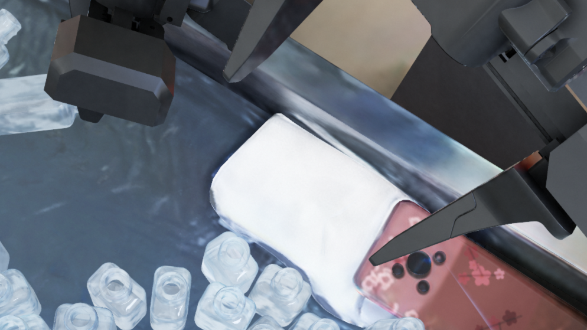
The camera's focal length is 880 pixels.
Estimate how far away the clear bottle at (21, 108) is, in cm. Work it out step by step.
True span ~ 3.6 cm
Edges: (18, 77), (24, 132)
Span in pixels = sqrt((24 - 18)**2 + (132 - 77)**2) = 55 px
Distance = focal length * true span / span in pixels = 880 * 3.6 / 55 = 57.6 cm
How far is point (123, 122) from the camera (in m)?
0.63
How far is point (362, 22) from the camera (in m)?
1.49
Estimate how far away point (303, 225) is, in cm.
62.1
